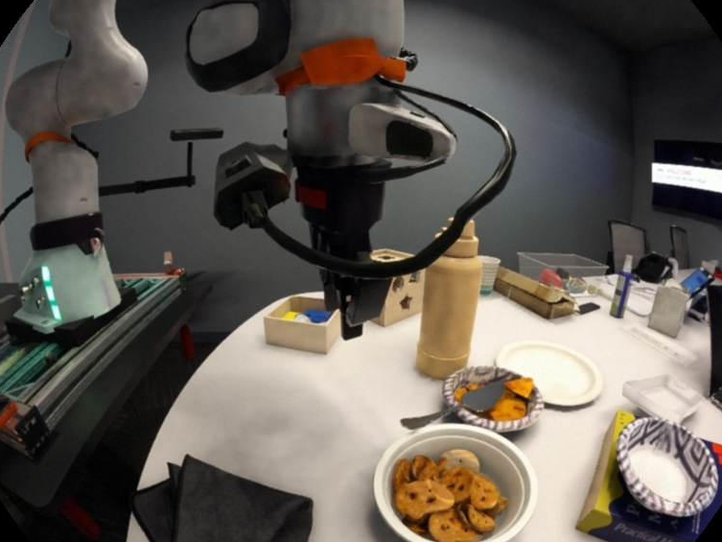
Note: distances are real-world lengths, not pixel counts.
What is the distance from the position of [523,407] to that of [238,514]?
37.8 cm

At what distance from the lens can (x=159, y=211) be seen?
1.624 m

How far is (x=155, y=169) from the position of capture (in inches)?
60.72

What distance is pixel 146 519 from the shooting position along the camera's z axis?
0.165 m

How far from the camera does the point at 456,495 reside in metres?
0.203

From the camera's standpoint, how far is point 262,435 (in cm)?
32.8

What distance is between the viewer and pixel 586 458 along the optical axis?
248 millimetres

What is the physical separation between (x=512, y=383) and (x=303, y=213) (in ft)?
1.257

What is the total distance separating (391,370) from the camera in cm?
48.7

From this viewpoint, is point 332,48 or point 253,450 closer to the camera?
point 332,48

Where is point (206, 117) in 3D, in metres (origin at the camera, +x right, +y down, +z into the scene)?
(-0.985, -0.980, 1.524)

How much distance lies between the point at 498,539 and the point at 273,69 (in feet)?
1.258

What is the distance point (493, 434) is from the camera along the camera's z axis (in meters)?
0.259

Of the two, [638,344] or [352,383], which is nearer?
[352,383]

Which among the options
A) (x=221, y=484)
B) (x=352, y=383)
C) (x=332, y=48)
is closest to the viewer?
(x=332, y=48)

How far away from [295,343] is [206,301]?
1.616 metres

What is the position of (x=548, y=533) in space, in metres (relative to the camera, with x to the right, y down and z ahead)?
(0.188, 0.263, 0.166)
